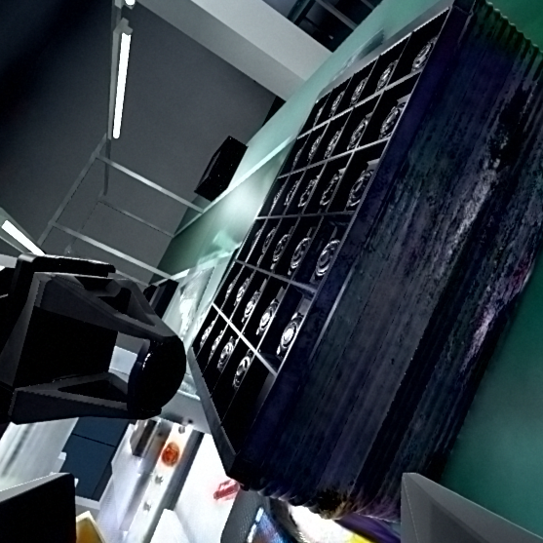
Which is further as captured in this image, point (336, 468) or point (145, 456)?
point (145, 456)

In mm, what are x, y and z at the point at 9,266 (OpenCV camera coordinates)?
(-171, -4, 288)

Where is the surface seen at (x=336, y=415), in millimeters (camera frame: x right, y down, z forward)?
(55, 118, 354)

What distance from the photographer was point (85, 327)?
0.300 m

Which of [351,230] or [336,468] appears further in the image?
[336,468]

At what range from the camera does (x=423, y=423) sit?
37.9 centimetres

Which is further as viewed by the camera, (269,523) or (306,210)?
(269,523)

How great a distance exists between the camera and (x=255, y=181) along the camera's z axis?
6.169 ft

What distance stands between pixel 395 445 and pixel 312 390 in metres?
0.098

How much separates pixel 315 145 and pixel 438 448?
378 mm

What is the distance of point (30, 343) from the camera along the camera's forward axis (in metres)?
0.257

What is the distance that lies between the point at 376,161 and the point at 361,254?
4.16 inches

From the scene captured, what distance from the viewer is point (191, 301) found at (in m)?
1.775

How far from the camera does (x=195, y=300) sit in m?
1.741

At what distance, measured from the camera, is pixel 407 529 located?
7.2cm

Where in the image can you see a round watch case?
(165,375)

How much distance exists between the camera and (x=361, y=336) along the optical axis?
35.2cm

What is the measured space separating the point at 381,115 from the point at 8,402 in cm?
37.8
